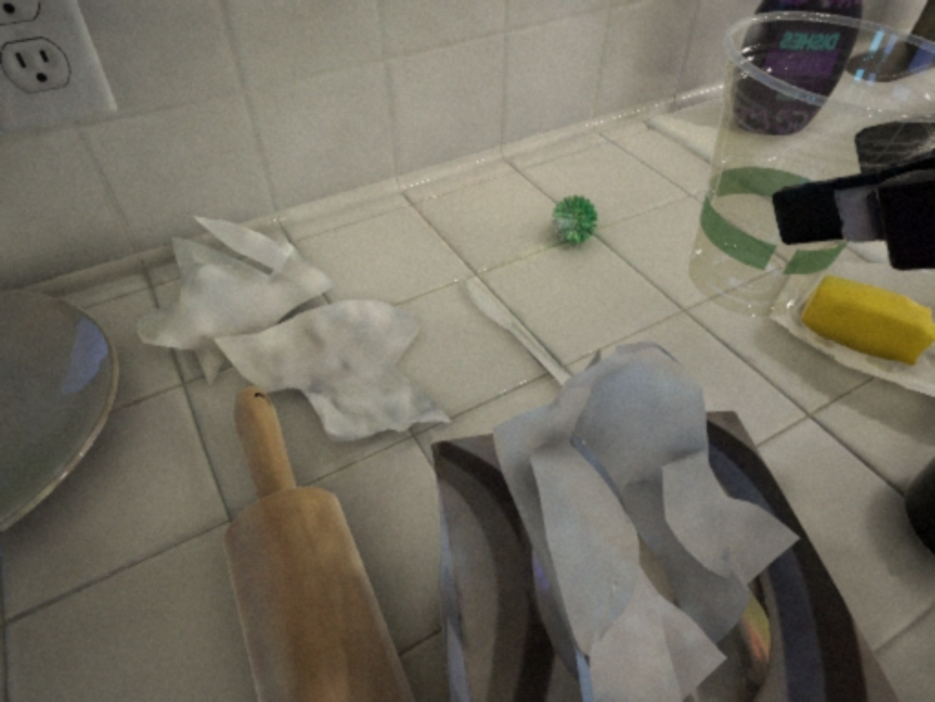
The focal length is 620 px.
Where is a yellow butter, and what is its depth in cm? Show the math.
Position in the image: (912, 326)
Edges: (860, 352), (880, 287)
Size in the image = √((880 - 860)² + (352 - 287)²) = 68 px
Real size ≈ 4.5 cm
Depth = focal length · real size / size in the image = 620 · 4.5 / 68 = 41.0 cm
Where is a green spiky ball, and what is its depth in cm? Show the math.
Position in the image: (576, 212)
Edges: (568, 197), (583, 242)
Size in the image = √((583 - 568)² + (242 - 197)²) = 47 px
Real size ≈ 3.9 cm
Depth = focal length · real size / size in the image = 620 · 3.9 / 47 = 51.4 cm
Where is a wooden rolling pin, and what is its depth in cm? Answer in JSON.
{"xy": [283, 567], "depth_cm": 26.5}
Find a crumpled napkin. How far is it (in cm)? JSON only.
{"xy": [207, 287], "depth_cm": 41.9}
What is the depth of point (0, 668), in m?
0.292
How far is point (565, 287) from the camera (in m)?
0.475
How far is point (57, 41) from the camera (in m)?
0.372
